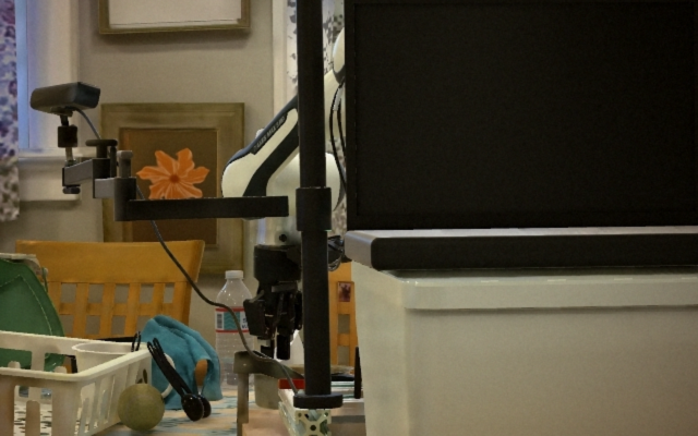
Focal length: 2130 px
the black measuring spoons seen at (193, 410) depth (from camera) (m):
3.11
camera-to-ball seen at (143, 401) distance (m):
2.98
the spot at pixel (556, 70) depth (from camera) (m):
2.18
